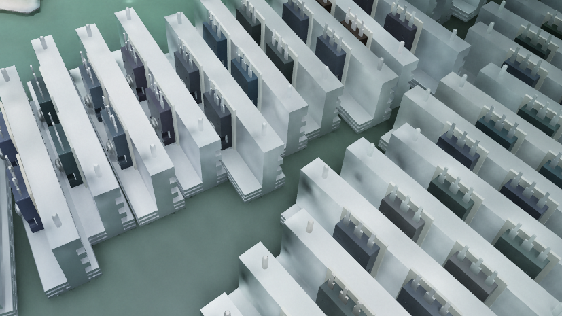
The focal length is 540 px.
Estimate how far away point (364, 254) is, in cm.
17.8
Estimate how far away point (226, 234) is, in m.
0.211
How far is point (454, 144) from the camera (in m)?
0.210
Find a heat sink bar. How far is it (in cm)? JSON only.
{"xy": [108, 215], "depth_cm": 19.8}
